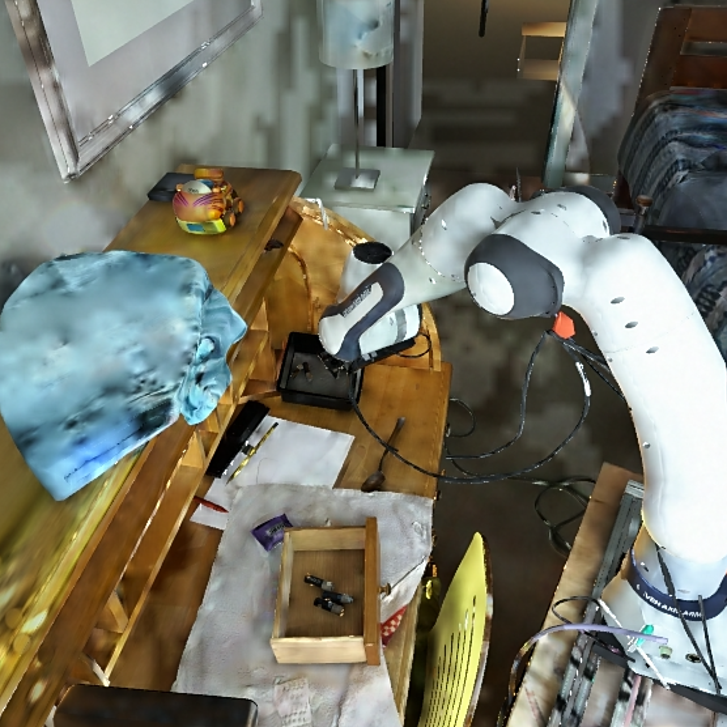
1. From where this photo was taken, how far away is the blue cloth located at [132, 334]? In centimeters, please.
80.1 cm
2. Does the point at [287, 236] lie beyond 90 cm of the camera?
yep
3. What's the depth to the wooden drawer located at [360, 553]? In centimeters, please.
112.6 cm
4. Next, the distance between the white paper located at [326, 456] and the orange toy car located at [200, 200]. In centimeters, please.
53.2 cm
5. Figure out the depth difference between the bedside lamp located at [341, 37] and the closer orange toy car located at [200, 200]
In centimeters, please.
84.0 cm
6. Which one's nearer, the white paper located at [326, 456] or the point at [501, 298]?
the point at [501, 298]
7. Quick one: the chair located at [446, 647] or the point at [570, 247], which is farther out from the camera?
the chair located at [446, 647]
